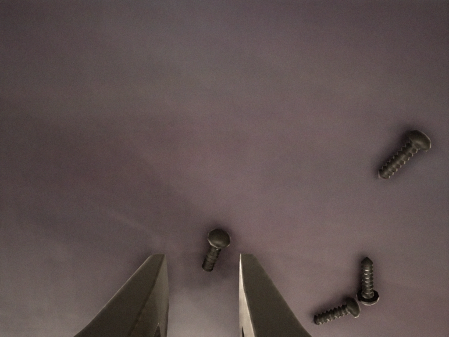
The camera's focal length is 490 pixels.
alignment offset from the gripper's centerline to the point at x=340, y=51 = Right 2.5 cm, then up 4.9 cm
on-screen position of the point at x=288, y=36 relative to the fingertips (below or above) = Above
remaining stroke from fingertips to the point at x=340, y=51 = 0.6 cm
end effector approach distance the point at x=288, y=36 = 0.5 cm
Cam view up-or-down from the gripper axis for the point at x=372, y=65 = Up
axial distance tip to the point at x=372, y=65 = 0.6 cm
